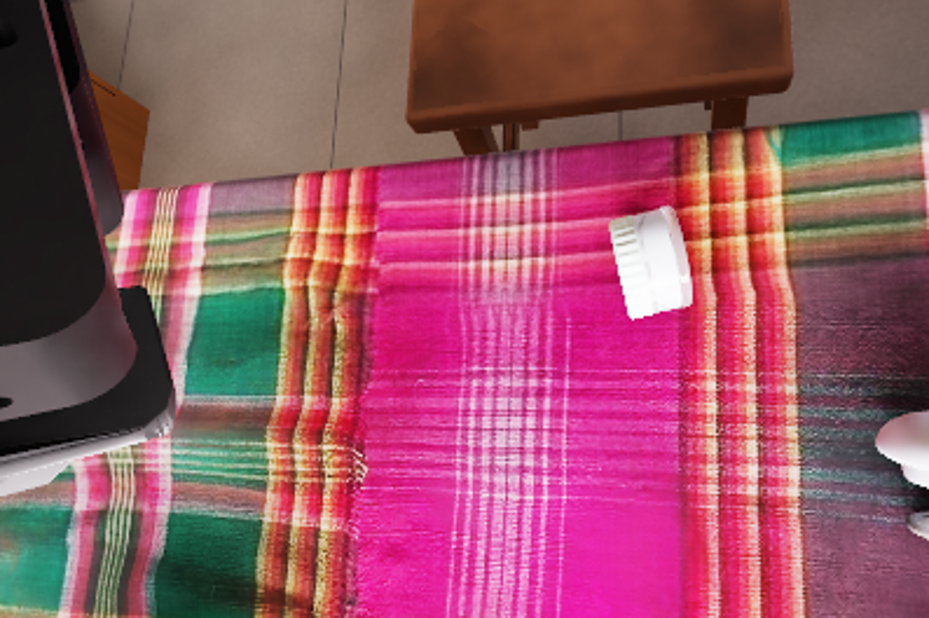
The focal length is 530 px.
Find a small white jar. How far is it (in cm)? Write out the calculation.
Position in the image: (665, 282)
Endpoints: (654, 211), (676, 308)
Span in the image = √((676 - 654)² + (308 - 211)²) = 99 px
Physical span ≈ 2.6 cm
Depth = focal length · physical span / span in the image = 530 · 2.6 / 99 = 13.9 cm
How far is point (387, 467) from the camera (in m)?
0.169
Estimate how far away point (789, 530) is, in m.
0.142
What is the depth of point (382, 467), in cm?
17.0
